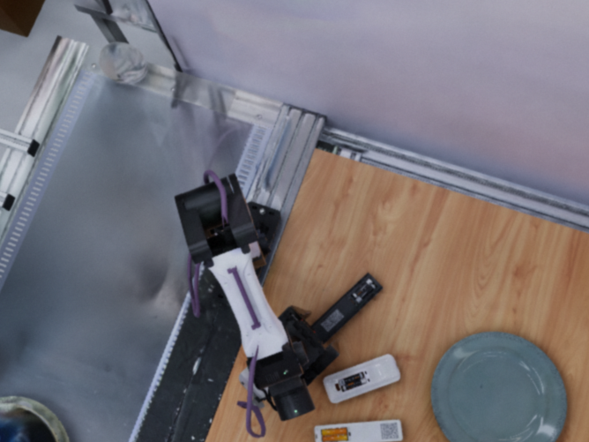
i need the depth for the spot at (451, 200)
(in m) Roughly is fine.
Approximately 1.4 m.
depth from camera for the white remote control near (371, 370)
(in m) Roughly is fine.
Approximately 1.3 m.
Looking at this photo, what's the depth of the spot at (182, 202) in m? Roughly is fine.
Approximately 1.0 m.
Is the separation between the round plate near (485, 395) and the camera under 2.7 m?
Yes.
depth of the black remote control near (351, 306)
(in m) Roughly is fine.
Approximately 1.4 m.
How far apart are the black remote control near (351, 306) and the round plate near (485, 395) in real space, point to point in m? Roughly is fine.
Approximately 0.3 m.
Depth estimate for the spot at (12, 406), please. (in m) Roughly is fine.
Approximately 1.3 m.
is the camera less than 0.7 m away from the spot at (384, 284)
No.
